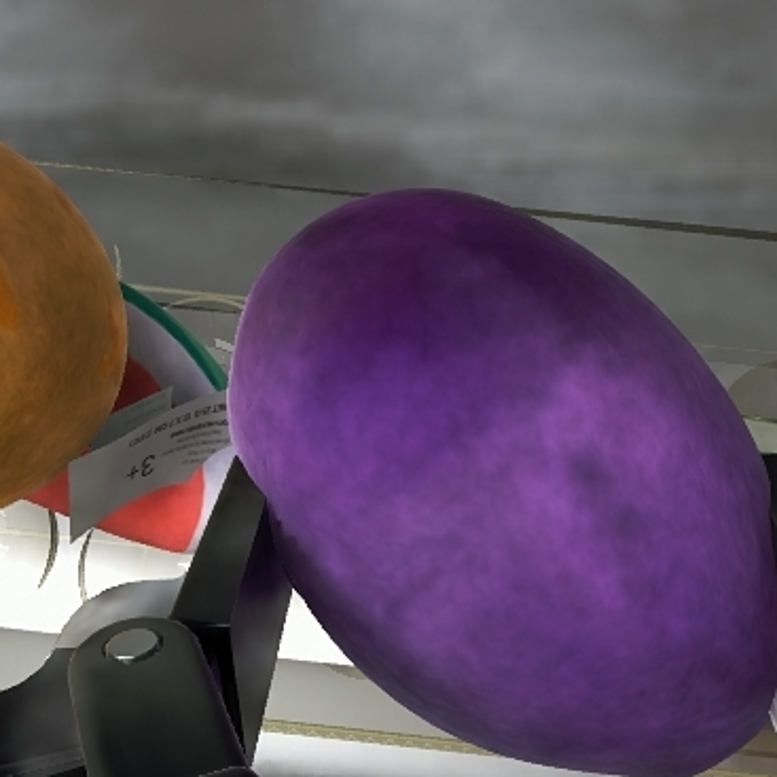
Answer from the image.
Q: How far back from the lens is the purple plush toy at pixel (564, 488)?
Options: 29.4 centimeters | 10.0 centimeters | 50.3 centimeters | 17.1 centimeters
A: 10.0 centimeters
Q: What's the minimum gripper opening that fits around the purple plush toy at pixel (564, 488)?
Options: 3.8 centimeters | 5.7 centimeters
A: 5.7 centimeters
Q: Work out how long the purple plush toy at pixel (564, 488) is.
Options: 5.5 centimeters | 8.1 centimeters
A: 8.1 centimeters
